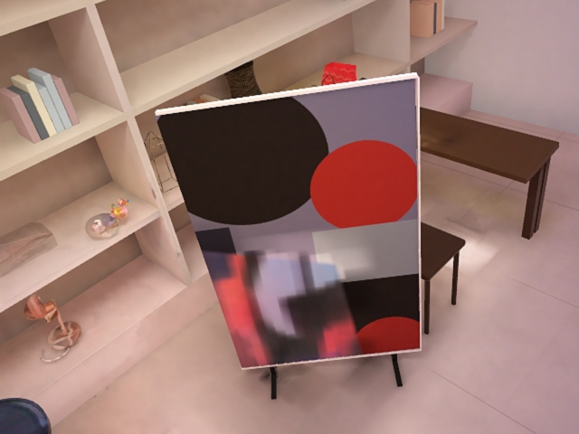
Query: Guess how far the copper decoration at (61, 334) is from the lens.
a) 2.8 meters b) 22.4 meters c) 5.6 meters d) 11.2 meters
Result: a) 2.8 meters
Query: Give the depth of the tall painting at (285, 283) relative to the camera.
a) 2.3 meters b) 1.6 meters
Result: a) 2.3 meters
Query: Estimate the distance between the camera and the dark brown stool at (434, 241).
a) 5.0 meters b) 2.7 meters
Result: b) 2.7 meters
Query: what depth is point (327, 134) at
a) 5.7 meters b) 3.3 meters c) 1.9 meters d) 1.1 meters
Result: c) 1.9 meters
Query: I'd like the distance from the camera to point (186, 202).
a) 2.0 meters b) 3.9 meters c) 0.6 meters d) 1.1 meters
Result: a) 2.0 meters
Query: Taking 0.8 meters as the threshold, is point (384, 78) beyond it from the camera?
a) No b) Yes
Result: b) Yes
Query: What's the distance to point (337, 214) from the camera position?
a) 2.1 meters b) 1.1 meters
Result: a) 2.1 meters
Query: Estimate how far from the lens point (271, 332) is.
a) 1.4 meters b) 0.8 meters c) 2.5 meters
Result: c) 2.5 meters
